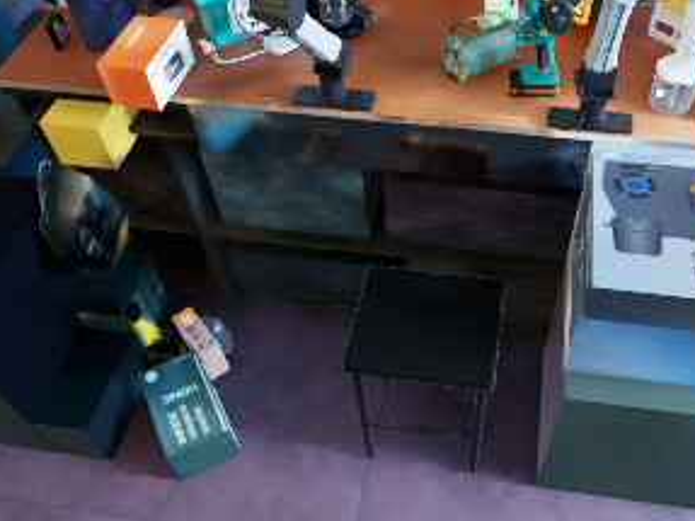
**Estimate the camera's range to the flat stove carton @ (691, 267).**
133 centimetres

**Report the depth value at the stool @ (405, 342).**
174 centimetres

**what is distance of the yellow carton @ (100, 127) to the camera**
182 centimetres

